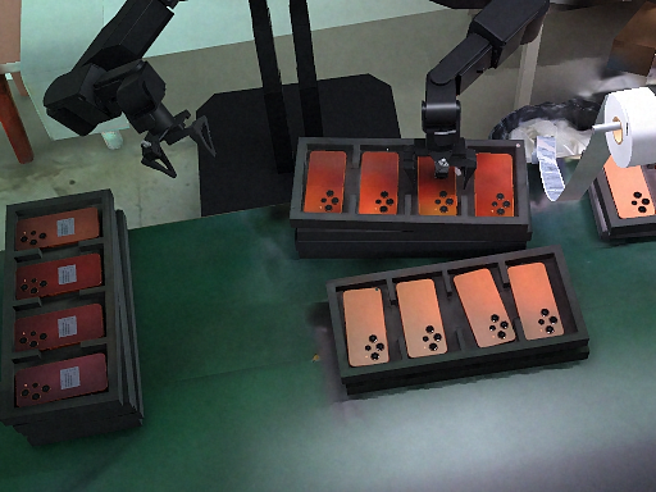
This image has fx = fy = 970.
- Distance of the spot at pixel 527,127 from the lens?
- 247 centimetres
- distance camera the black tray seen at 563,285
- 194 centimetres
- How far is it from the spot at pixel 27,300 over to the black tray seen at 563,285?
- 106 centimetres
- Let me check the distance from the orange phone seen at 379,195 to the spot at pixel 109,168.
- 144 centimetres
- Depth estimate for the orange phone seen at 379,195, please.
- 202 centimetres
